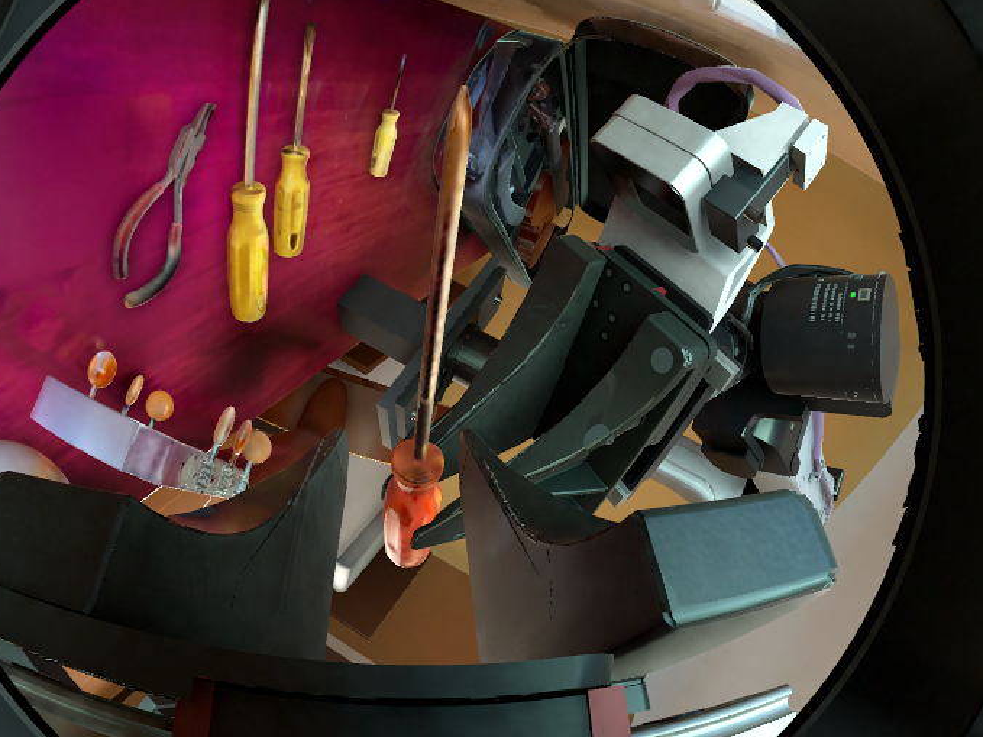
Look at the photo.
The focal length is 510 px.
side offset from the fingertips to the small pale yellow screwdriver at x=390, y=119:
left 2.9 cm
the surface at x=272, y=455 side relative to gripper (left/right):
left
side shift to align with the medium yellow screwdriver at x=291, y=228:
left 10.2 cm
